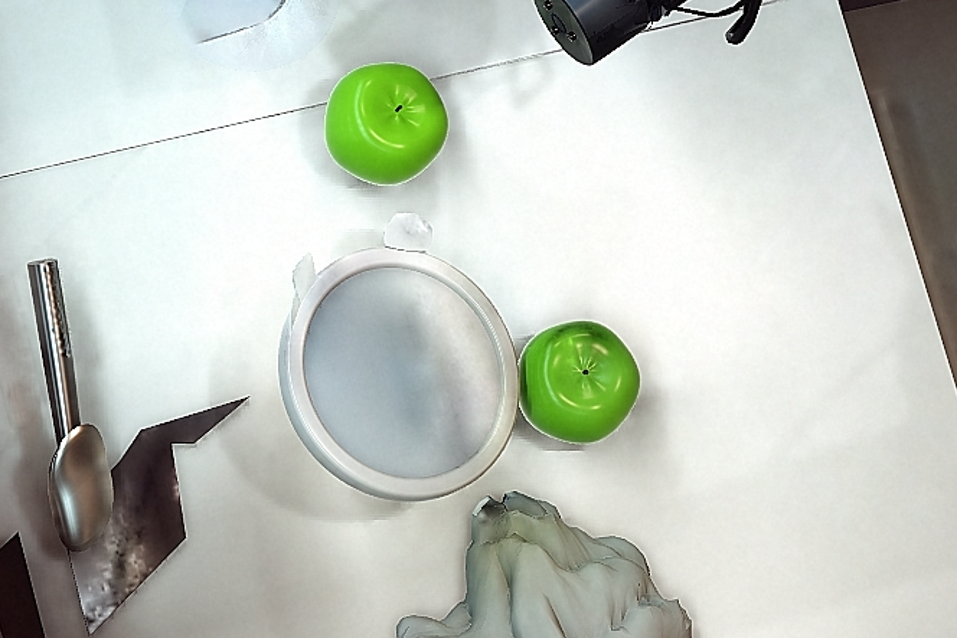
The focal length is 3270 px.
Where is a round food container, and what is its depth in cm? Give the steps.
Location: (287, 359)
Edges: (309, 285), (490, 466)
Size in pixels = √((490 - 309)² + (466 - 285)²) = 256 px
Real size ≈ 16.1 cm
Distance = focal length × real size / size in pixels = 3270 × 16.1 / 256 = 205.7 cm
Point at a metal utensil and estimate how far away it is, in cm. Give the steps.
Location: (71, 480)
Edges: (51, 258), (87, 548)
Size in pixels = √((87 - 51)² + (548 - 258)²) = 292 px
Real size ≈ 18.4 cm
Distance = focal length × real size / size in pixels = 3270 × 18.4 / 292 = 206.1 cm
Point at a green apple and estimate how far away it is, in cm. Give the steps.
Location: (585, 392)
Edges: (577, 321), (581, 443)
Size in pixels = √((581 - 577)² + (443 - 321)²) = 122 px
Real size ≈ 7.9 cm
Distance = focal length × real size / size in pixels = 3270 × 7.9 / 122 = 211.7 cm
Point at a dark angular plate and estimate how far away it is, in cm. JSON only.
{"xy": [154, 524], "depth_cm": 208.6}
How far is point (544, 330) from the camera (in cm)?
212.0
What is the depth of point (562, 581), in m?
2.068
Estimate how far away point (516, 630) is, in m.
2.056
